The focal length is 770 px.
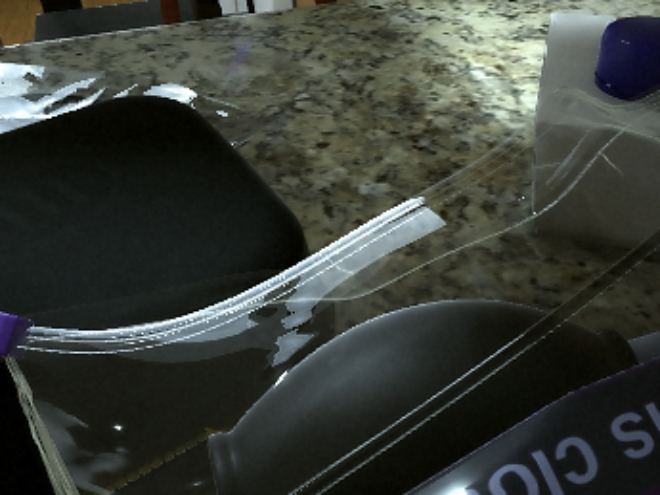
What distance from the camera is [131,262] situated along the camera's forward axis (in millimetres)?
172

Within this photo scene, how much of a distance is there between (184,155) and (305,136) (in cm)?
13.7

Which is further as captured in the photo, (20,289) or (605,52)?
(605,52)

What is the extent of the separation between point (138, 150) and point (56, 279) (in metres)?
0.05

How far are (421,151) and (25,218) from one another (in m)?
0.18

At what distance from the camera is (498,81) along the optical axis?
367 mm

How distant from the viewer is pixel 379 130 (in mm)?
333

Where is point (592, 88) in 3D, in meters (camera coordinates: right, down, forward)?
(0.089, -0.054, 0.255)

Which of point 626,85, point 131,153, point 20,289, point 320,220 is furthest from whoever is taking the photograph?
point 320,220

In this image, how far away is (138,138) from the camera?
0.674 ft

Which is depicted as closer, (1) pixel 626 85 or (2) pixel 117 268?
(2) pixel 117 268

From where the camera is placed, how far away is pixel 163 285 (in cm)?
16.7

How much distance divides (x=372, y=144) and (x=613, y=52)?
0.364 feet

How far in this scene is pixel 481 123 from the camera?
33.4cm

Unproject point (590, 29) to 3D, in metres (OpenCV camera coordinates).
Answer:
(0.103, -0.086, 0.296)

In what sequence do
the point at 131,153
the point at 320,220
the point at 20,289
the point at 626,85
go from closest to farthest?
the point at 20,289, the point at 131,153, the point at 626,85, the point at 320,220

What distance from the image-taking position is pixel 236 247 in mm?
175

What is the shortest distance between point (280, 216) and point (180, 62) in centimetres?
24.3

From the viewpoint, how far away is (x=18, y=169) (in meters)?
0.20

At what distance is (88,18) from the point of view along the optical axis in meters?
1.54

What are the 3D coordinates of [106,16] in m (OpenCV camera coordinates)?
(-0.453, -0.469, 1.549)

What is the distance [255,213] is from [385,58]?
0.765 ft

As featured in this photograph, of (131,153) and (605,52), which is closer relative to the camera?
(131,153)
